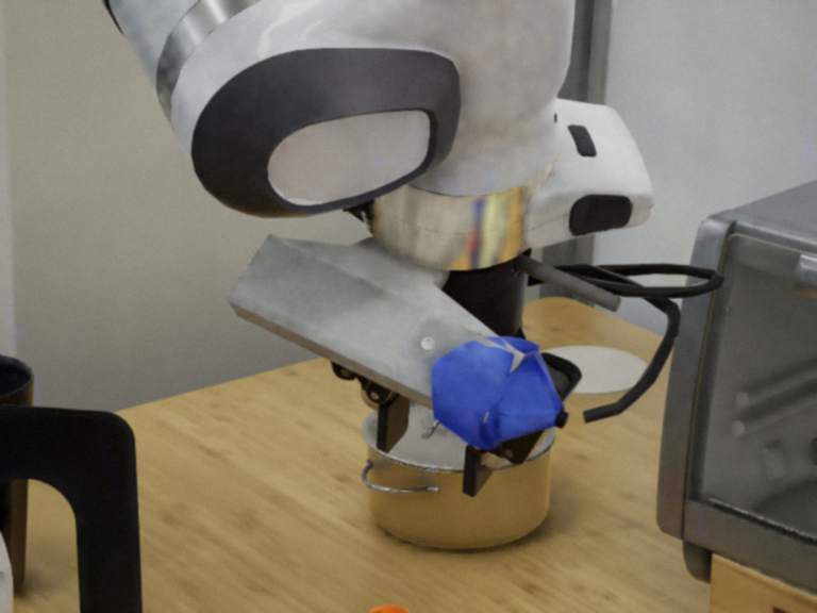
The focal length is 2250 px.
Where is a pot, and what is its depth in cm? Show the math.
Position in the image: (433, 497)
Edge pixels: (368, 499), (548, 491)
Size in pixels = √((548 - 368)² + (499 - 491)²) = 180 px
Physical size ≈ 11.2 cm
Depth = focal length · physical size / size in pixels = 2250 · 11.2 / 180 = 140.0 cm
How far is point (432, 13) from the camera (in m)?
0.897
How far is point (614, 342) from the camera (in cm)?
170.8
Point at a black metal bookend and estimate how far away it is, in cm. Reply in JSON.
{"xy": [28, 449], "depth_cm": 119.2}
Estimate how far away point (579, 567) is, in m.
1.354
